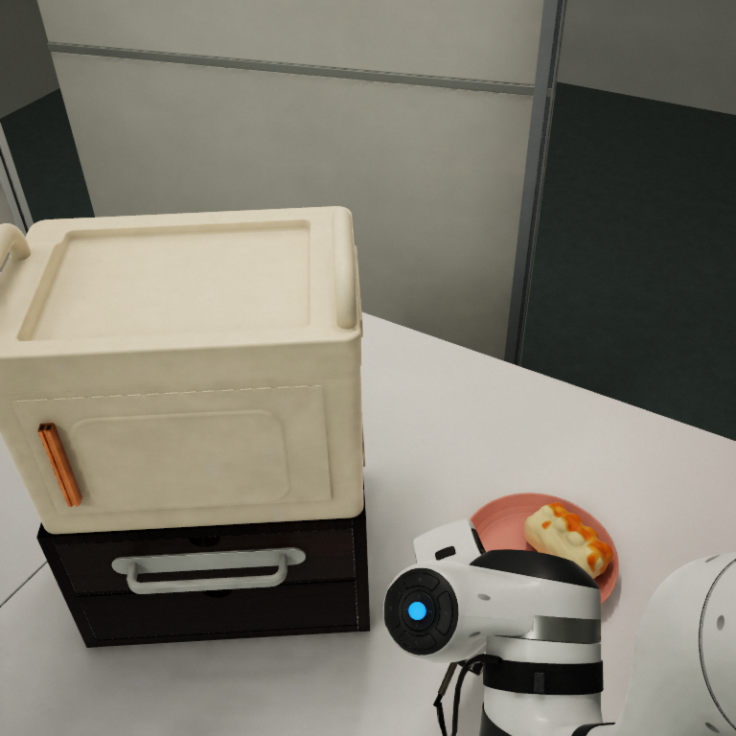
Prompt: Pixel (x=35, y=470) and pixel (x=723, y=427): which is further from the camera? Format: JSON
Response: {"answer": "pixel (x=723, y=427)"}

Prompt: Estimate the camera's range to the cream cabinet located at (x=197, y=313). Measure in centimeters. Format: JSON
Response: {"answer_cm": 79}

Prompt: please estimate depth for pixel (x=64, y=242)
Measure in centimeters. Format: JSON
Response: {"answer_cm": 87}

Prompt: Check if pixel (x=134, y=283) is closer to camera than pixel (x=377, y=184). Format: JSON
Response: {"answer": true}

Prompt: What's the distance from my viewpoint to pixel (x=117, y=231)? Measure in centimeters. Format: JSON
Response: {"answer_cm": 89}

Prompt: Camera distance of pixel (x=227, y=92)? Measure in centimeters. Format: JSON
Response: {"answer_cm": 163}

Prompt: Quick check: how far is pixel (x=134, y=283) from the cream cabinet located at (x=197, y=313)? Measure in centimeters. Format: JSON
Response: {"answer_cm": 9}

